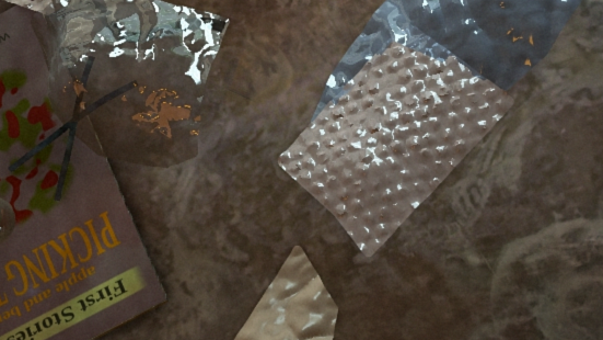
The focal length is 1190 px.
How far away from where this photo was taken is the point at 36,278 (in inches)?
29.43

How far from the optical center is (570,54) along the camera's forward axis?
72.5cm

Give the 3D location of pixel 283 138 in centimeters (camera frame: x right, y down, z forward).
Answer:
(-1.1, -2.0, 74.5)

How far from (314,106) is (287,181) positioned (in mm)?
50

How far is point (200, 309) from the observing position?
2.395 ft

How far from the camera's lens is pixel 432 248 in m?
0.714

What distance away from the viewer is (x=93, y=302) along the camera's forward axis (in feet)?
2.420

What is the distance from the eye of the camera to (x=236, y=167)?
29.37 inches

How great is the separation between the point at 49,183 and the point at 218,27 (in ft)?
0.513

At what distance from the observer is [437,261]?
0.712 metres

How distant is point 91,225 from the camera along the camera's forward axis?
2.456ft

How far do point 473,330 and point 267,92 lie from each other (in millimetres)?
195

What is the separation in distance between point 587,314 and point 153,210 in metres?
0.270

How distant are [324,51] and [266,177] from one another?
0.291 feet

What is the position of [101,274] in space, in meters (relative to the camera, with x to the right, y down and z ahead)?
(-0.126, 0.066, 0.740)

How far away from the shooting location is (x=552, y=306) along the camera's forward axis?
0.695m

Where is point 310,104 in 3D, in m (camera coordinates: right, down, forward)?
(0.005, -0.041, 0.747)
